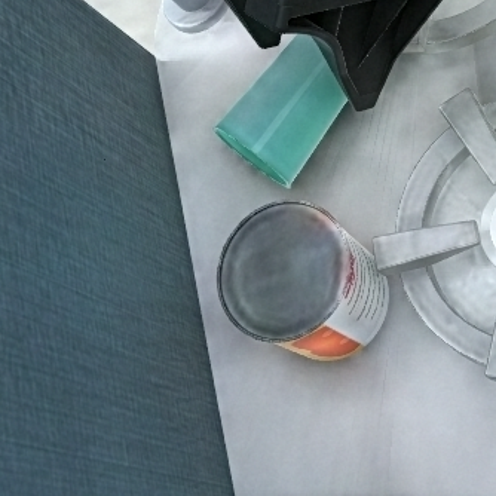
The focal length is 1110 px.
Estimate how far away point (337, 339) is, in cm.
48.8
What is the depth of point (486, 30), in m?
0.53
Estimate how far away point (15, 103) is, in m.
0.47
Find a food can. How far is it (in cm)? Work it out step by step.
Location: (293, 279)
Edge pixels: (236, 225), (363, 347)
Size in the image = sqrt((363 - 236)^2 + (347 - 225)^2) = 176 px
Actual size ≈ 8.0 cm
Depth = focal length * actual size / size in the image = 1110 * 8.0 / 176 = 50.5 cm
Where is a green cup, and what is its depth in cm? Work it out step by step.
Location: (306, 94)
Edge pixels: (256, 79), (321, 139)
Size in the image = sqrt((321 - 256)^2 + (139 - 79)^2) = 88 px
Actual size ≈ 4.3 cm
Depth = focal length * actual size / size in the image = 1110 * 4.3 / 88 = 54.2 cm
